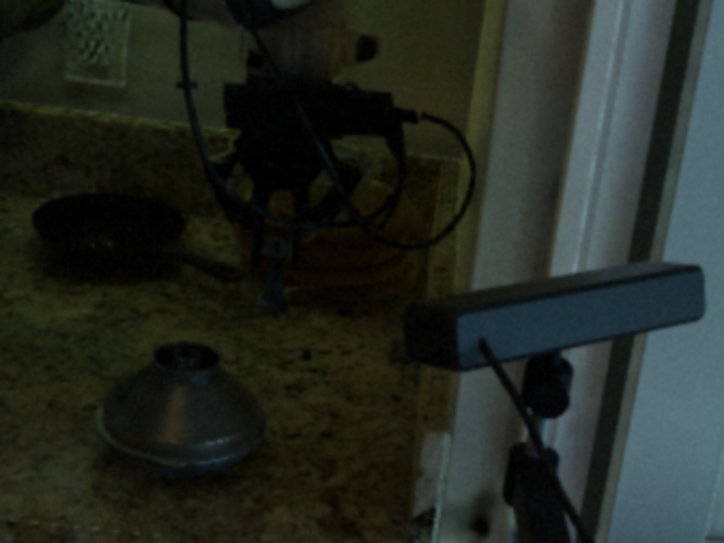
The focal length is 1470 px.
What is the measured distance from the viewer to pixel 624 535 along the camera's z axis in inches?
43.54

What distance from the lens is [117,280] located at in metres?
1.544

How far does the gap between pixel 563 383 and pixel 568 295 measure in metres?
0.055

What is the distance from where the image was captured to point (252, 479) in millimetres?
1227

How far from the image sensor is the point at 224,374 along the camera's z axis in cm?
123.5

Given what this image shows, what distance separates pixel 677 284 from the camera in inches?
30.48

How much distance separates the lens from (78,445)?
1251mm

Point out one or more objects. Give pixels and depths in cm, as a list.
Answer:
- small black frying pan (97, 230): 164.1 cm

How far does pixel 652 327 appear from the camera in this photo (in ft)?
2.513

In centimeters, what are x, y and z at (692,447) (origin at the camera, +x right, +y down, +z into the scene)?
(24.4, 13.1, 107.6)

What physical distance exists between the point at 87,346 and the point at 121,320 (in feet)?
0.206

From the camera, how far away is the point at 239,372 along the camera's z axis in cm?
139.0

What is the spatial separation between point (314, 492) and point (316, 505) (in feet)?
0.061

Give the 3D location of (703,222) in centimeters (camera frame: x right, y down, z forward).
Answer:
(23.7, -3.4, 100.2)
